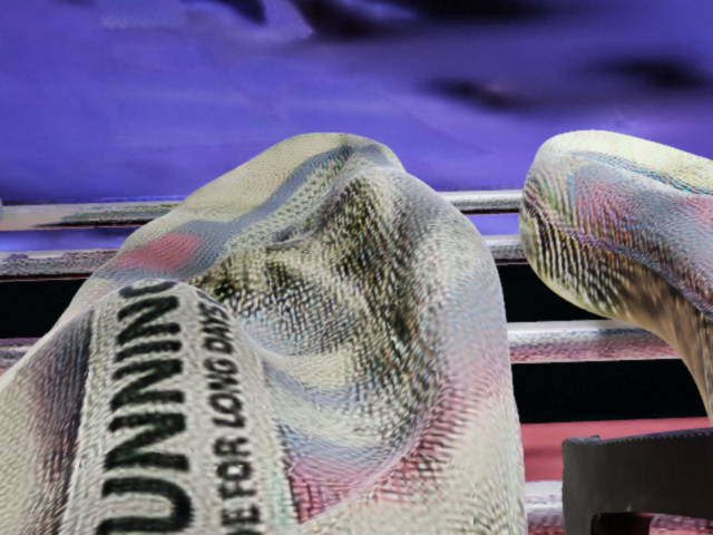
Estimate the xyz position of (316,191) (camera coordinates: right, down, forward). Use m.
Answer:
(-0.014, -0.027, 0.246)

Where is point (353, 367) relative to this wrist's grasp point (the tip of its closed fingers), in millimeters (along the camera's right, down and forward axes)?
(16, -16, 7)

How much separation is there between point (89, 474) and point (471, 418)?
0.136ft

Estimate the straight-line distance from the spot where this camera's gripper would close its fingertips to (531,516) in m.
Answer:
0.053

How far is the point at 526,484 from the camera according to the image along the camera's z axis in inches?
4.93

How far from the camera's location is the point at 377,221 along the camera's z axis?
12.2cm

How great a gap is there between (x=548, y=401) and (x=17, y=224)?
13.81 inches

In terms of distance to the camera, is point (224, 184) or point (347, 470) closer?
point (347, 470)

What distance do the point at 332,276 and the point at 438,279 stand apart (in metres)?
0.029

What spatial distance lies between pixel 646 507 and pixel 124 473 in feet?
0.171

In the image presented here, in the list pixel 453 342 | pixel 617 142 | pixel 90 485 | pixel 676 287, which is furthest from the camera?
pixel 617 142

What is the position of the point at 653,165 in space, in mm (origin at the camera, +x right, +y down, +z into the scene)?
(112, -39, 266)

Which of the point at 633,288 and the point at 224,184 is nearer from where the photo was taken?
the point at 633,288

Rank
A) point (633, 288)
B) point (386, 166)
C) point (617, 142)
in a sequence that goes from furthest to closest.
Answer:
point (617, 142) → point (386, 166) → point (633, 288)

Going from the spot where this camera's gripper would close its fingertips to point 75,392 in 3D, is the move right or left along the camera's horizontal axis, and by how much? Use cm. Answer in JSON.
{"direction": "left", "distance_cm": 1.8}

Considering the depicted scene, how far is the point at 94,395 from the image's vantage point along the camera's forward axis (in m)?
0.083

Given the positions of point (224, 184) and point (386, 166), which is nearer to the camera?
point (386, 166)

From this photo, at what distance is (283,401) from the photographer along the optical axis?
0.291 ft

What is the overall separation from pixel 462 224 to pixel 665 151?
193 mm

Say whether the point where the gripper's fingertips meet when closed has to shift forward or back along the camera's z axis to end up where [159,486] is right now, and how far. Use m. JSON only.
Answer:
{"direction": "back", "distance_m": 0.029}

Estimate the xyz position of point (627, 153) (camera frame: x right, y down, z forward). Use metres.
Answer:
(0.106, -0.045, 0.275)

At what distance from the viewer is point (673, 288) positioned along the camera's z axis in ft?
0.465

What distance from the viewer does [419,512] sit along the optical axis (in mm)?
70

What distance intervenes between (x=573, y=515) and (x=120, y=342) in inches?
2.47

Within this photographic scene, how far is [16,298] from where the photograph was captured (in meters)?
0.452

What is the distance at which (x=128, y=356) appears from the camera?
87 mm

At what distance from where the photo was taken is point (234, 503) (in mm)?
70
